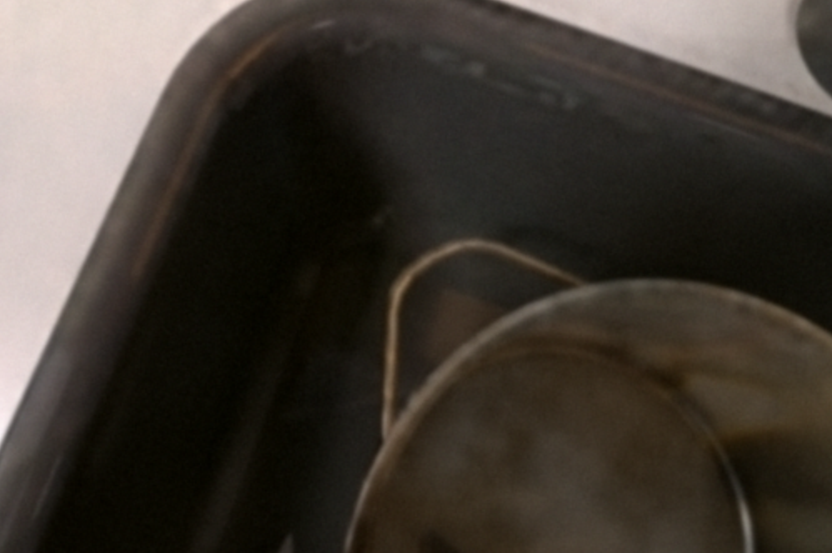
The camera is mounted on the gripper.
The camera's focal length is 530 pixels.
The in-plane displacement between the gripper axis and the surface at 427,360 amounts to 2.0 centimetres to the right and 0.9 centimetres up.
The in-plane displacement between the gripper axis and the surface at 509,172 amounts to 3.4 centimetres to the right and 6.4 centimetres up.
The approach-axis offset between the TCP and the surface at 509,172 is 4.6 centimetres.
